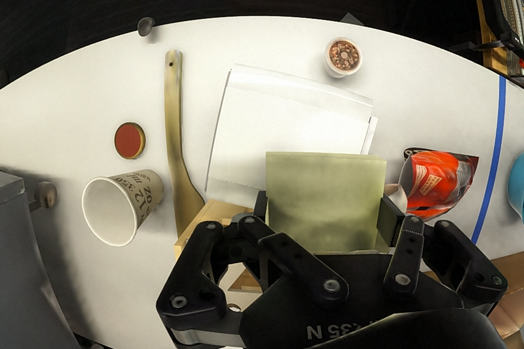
if the hand moves 10 cm straight ahead, does it still fall short of the paper cup seen at (113, 223) No.
Ignoring left-right and up-down, how far ahead of the fingers along the tool axis is the red chip bag seen at (453, 174)? Approximately 7.7 cm.
Tell me how much farther the gripper must advance to line up with the wooden spatula seen at (185, 192). Approximately 14.7 cm.
How much distance separates the camera from the small white cup seen at (341, 53)? Approximately 23.2 cm.
How far do the fingertips need to slide left or right to match up with the wooden spatula seen at (185, 192)? Left 16.7 cm.
Report the horizontal and vertical correction that brings the gripper in line with the paper cup seen at (113, 223). Left 25.7 cm, then down 7.5 cm.
Required end-effector translation to the red disc seen at (129, 134)? Left 25.2 cm, then up 3.1 cm, then forward 15.3 cm.
